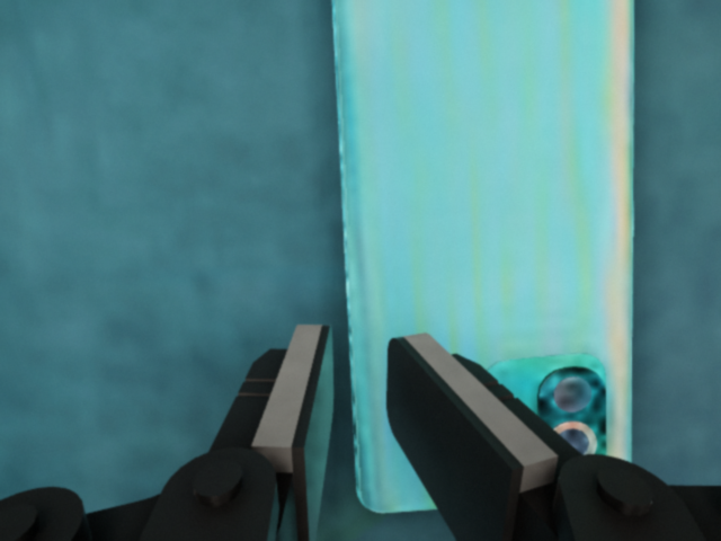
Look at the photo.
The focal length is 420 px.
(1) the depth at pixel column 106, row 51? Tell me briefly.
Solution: Estimated at 102 mm.
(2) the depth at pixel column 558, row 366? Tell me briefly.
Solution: Estimated at 103 mm.
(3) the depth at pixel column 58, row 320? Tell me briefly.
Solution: Estimated at 112 mm.
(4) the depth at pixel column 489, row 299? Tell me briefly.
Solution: Estimated at 101 mm.
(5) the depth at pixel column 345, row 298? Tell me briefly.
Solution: Estimated at 110 mm.
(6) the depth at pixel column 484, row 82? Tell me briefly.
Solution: Estimated at 94 mm.
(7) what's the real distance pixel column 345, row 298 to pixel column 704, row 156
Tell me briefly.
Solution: 95 mm
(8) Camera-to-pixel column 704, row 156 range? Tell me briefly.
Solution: Maybe 104 mm.
